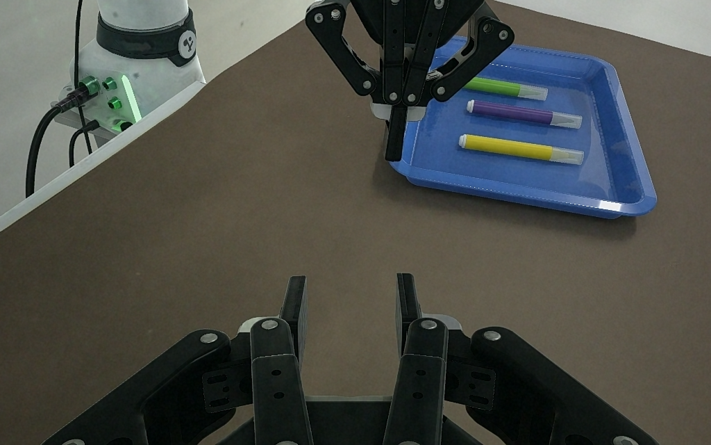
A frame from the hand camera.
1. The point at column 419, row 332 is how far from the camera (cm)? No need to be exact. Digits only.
16
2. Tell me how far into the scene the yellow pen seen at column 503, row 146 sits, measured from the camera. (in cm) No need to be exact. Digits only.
60
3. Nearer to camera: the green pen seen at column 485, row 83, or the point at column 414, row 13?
point at column 414, row 13
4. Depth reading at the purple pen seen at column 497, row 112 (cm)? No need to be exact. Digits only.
66
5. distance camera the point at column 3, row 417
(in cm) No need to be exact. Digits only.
37
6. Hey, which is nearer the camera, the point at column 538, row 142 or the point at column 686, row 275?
point at column 686, row 275
